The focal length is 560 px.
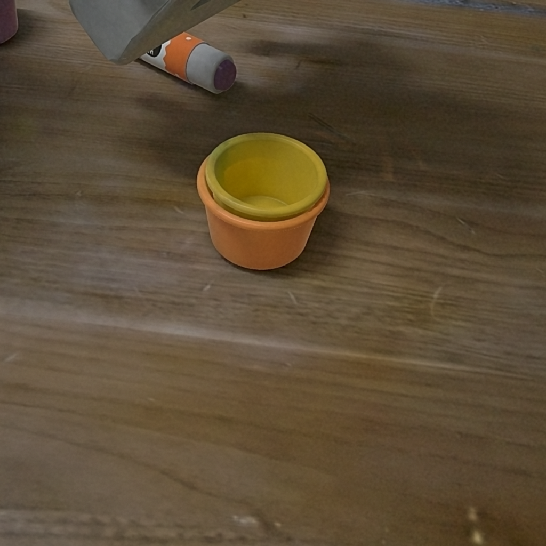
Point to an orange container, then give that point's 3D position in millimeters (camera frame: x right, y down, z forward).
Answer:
(256, 251), at (-8, -10, 258)

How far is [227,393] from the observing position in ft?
0.762

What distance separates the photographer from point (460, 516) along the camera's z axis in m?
0.209

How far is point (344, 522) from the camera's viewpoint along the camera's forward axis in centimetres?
20.4

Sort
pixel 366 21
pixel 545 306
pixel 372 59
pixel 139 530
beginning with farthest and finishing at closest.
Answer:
1. pixel 366 21
2. pixel 372 59
3. pixel 545 306
4. pixel 139 530

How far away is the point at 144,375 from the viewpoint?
0.234 meters

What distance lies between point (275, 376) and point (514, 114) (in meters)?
0.266

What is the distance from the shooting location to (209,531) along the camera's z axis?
198 millimetres

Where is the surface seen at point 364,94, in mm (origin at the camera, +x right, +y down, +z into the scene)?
(62, -122, 382)

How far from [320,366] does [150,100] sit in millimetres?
212

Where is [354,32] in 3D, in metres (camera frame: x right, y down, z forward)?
(0.063, -0.187, 0.436)

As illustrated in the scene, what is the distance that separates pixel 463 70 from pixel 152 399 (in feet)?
1.094

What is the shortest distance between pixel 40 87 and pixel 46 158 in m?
0.071

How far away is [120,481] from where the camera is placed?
20.6cm

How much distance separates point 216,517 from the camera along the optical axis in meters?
0.201

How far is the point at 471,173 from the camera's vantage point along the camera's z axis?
0.338 metres

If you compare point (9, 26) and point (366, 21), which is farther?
point (366, 21)

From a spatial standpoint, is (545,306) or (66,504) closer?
(66,504)
